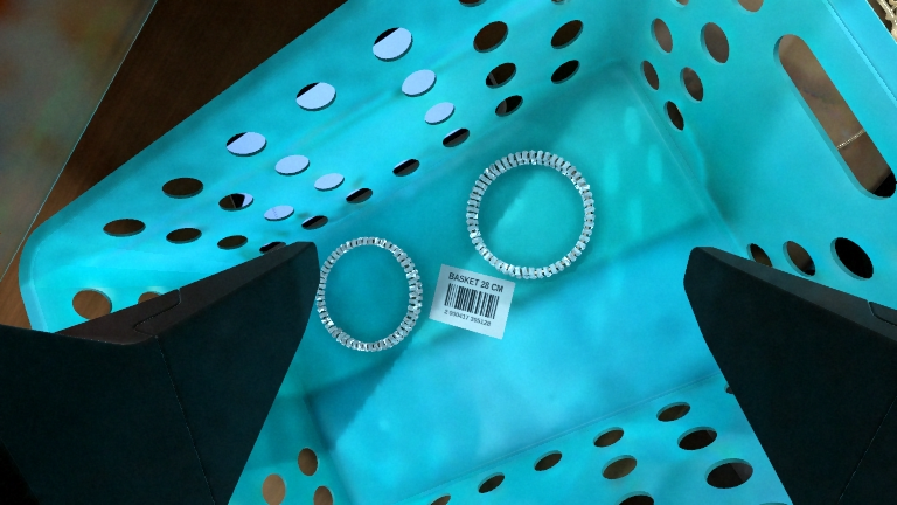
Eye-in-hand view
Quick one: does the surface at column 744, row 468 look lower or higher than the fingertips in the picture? Lower.
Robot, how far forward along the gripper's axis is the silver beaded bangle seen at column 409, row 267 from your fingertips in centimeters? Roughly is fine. 12 centimetres.
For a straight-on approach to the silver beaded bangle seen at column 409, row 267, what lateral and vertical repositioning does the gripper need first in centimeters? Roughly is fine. 4 centimetres to the left, then 7 centimetres down.
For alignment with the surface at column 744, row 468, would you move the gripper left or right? Right.
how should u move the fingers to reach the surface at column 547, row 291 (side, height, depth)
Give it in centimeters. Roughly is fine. 3 centimetres to the right, then 7 centimetres down, then 11 centimetres forward.
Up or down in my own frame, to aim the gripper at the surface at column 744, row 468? Down.
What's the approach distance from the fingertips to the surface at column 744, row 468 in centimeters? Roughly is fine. 17 centimetres.
